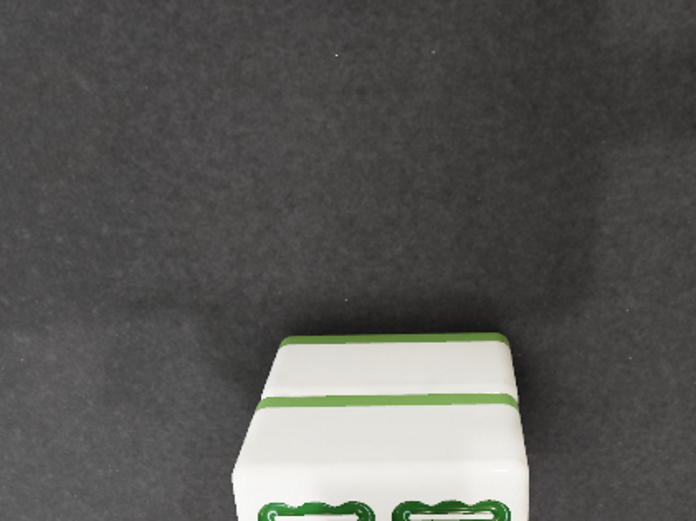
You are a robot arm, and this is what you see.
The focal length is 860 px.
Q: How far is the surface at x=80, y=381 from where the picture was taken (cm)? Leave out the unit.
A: 17.4
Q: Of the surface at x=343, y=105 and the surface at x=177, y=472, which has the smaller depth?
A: surface at x=343, y=105
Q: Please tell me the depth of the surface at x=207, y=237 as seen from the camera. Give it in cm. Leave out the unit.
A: 16.0
